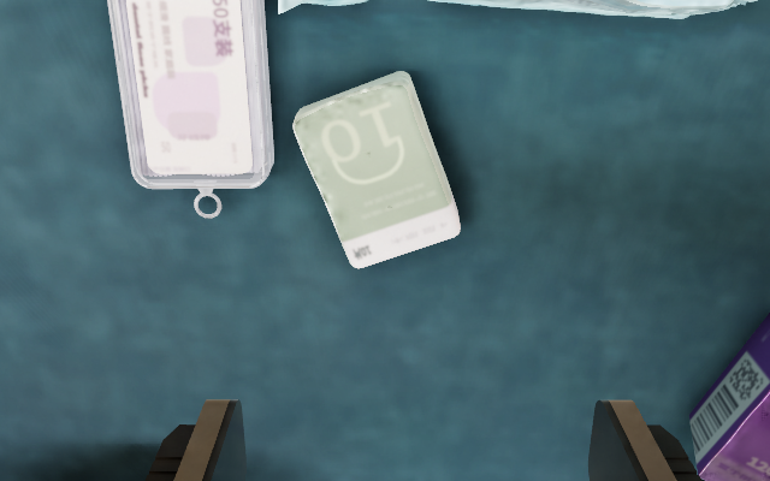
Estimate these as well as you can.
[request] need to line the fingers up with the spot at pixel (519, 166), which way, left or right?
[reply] Right.
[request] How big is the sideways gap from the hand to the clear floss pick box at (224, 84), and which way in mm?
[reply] Left: 71mm.
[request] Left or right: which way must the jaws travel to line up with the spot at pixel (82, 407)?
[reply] Left.
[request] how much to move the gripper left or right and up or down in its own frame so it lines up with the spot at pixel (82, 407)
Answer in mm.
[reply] Left: 163mm / down: 125mm.
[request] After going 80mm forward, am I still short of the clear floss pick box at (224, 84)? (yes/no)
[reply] Yes.
